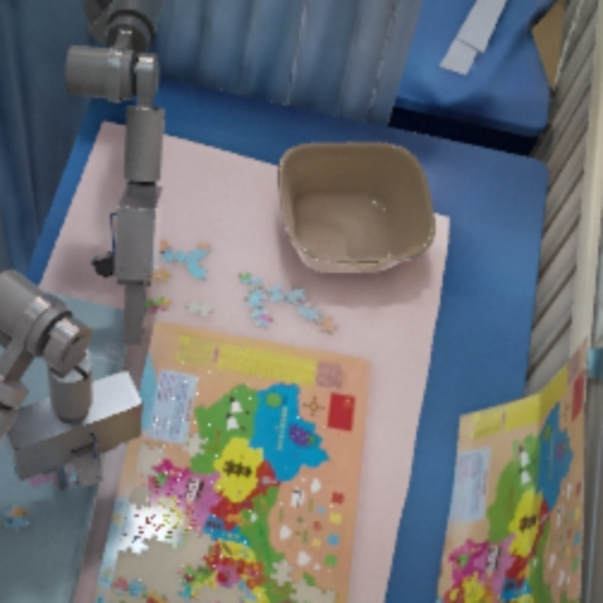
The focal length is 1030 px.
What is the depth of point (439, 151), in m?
1.584
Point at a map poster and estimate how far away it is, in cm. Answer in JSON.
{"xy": [520, 496], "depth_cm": 124.0}
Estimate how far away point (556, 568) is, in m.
1.095
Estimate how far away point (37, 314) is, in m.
0.944
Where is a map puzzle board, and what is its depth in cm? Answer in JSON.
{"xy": [230, 443], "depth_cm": 132.4}
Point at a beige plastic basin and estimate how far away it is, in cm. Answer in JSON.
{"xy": [391, 211], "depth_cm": 150.6}
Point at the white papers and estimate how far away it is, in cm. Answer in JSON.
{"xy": [477, 25], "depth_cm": 170.2}
